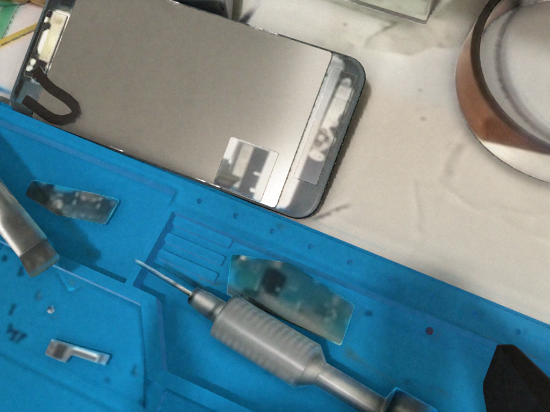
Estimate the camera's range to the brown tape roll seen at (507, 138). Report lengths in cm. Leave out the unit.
21.9

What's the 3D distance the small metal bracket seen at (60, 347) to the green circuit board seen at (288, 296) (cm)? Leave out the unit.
8.2

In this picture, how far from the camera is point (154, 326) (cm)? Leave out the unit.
20.2

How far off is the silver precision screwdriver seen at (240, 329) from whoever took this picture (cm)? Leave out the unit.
19.1

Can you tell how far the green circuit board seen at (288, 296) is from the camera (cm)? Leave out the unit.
20.9

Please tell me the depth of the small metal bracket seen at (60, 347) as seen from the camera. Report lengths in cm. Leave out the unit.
20.7

